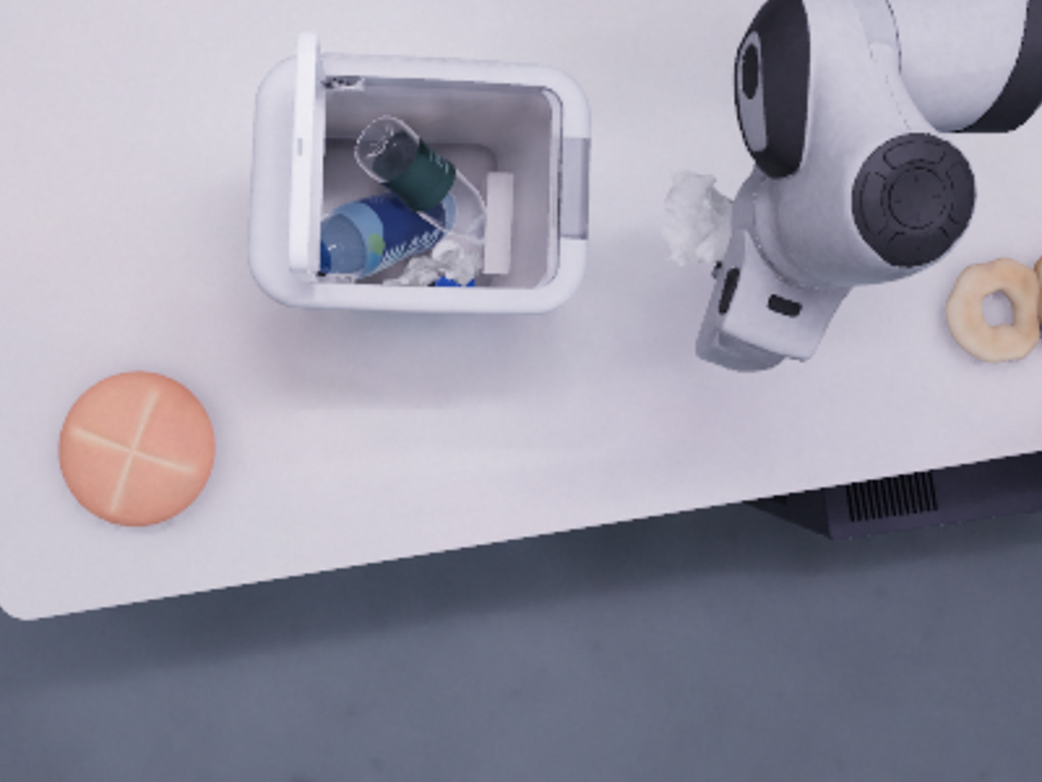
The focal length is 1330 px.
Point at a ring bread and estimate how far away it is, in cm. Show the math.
Location: (962, 306)
Edge pixels: (992, 261), (992, 361)
Size in pixels = 361 - 261 = 100 px
Real size ~ 10.2 cm
Distance = focal length * real size / size in pixels = 1330 * 10.2 / 100 = 135.7 cm
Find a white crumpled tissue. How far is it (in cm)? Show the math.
Location: (675, 204)
Edge pixels: (685, 265), (705, 175)
Size in pixels = sqrt((705 - 685)**2 + (265 - 175)**2) = 92 px
Real size ~ 6.8 cm
Distance = focal length * real size / size in pixels = 1330 * 6.8 / 92 = 98.3 cm
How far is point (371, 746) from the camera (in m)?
2.055
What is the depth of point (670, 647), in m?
2.095
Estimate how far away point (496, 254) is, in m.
1.250
